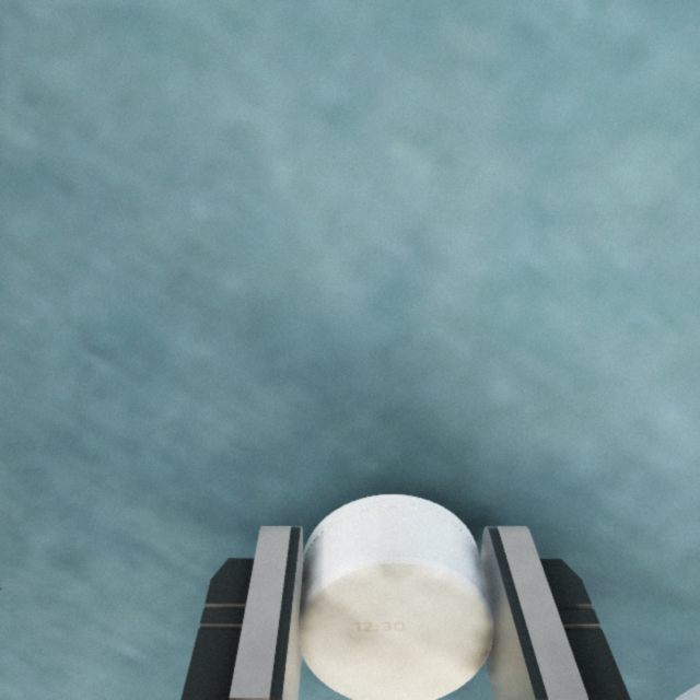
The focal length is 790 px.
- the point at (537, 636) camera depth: 0.107 metres
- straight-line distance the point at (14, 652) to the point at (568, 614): 0.116 metres
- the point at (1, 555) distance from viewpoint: 0.155 metres
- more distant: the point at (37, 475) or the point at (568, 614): the point at (37, 475)
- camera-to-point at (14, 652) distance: 0.166 metres
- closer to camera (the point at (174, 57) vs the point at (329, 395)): the point at (174, 57)
